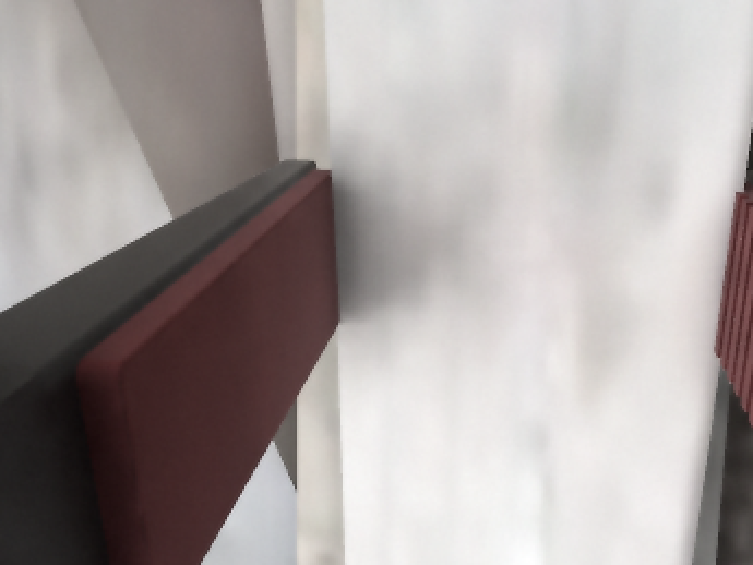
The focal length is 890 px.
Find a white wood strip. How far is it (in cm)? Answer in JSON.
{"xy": [505, 149], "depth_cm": 11.1}
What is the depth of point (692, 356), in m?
0.12
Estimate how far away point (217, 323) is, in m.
0.07
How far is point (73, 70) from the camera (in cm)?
13.3
